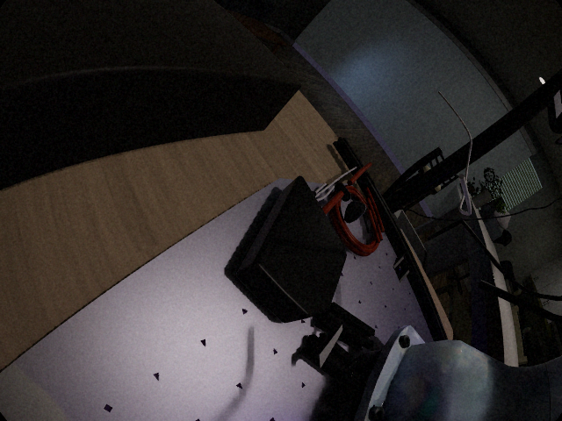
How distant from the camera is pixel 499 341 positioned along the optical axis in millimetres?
298

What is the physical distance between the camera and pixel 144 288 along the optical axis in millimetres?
129

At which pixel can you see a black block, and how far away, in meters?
(301,232), 0.194 meters

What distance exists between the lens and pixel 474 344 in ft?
1.481

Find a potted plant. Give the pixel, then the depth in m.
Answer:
(500, 206), 1.059 m

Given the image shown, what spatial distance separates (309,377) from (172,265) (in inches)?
5.54

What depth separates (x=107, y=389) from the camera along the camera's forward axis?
8.2 centimetres

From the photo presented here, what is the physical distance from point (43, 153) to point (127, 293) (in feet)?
0.380

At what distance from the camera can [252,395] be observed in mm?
131

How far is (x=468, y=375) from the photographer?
11.2 cm

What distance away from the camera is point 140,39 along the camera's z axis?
125 mm

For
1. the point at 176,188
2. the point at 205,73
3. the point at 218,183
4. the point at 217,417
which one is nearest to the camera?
the point at 217,417

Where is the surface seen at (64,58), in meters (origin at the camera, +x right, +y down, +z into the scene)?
(-0.128, -0.090, 0.078)

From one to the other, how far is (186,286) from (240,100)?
176mm

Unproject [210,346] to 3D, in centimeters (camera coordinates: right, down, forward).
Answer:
(-4.7, 9.0, 13.5)

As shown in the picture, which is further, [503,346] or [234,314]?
[503,346]

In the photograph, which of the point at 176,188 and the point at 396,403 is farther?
the point at 176,188

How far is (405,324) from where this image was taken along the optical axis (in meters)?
0.279

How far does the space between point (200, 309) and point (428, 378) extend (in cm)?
18.1

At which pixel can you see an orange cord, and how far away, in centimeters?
(340,224), 27.2 centimeters
